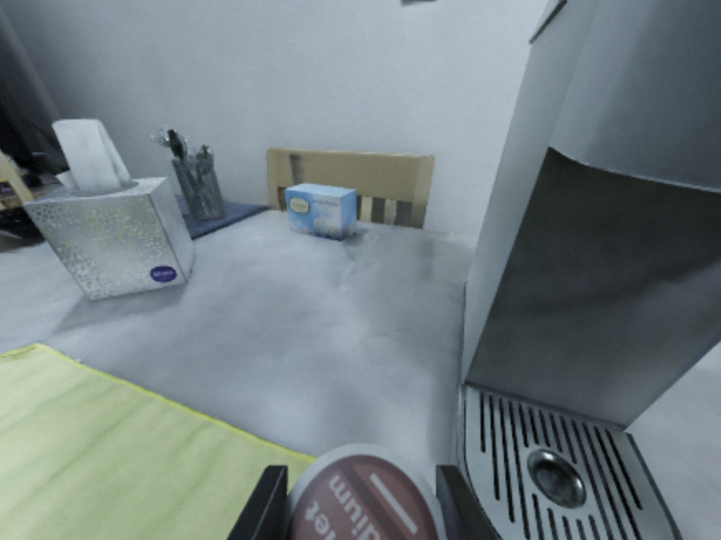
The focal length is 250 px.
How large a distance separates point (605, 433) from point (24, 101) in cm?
186.1

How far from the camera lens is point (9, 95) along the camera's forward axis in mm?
1014

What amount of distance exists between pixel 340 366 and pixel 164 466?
142 mm

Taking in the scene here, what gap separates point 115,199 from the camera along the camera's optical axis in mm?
294

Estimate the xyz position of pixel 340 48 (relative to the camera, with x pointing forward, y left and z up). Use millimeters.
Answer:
(561, 45, 474)

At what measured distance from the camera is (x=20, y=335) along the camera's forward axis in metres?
0.279

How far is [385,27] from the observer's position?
1.701 ft

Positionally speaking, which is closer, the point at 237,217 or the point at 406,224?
the point at 237,217

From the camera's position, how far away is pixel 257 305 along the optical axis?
0.326 metres

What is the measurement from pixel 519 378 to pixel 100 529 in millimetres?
273

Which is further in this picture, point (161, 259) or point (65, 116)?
point (65, 116)

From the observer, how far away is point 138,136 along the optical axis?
88.2 centimetres

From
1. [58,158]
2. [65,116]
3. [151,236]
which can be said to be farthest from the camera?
[58,158]

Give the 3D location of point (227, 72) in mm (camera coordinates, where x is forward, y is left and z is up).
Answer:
(669, 345, 509)

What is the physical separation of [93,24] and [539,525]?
1.342 metres

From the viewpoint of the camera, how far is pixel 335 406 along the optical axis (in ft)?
0.689

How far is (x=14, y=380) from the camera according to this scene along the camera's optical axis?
22.4 cm
